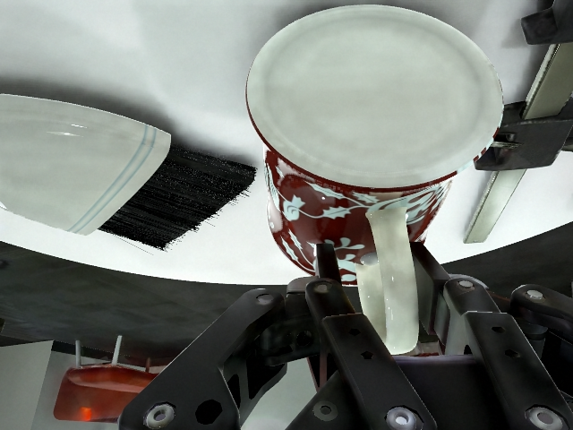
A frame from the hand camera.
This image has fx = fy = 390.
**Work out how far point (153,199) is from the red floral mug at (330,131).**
About 0.174 meters

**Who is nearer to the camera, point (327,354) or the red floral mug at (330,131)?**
Point (327,354)

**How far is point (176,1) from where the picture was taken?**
About 0.160 meters

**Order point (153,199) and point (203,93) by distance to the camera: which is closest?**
Point (203,93)

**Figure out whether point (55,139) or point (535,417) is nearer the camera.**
Point (535,417)

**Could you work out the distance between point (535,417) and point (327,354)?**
About 0.045 meters

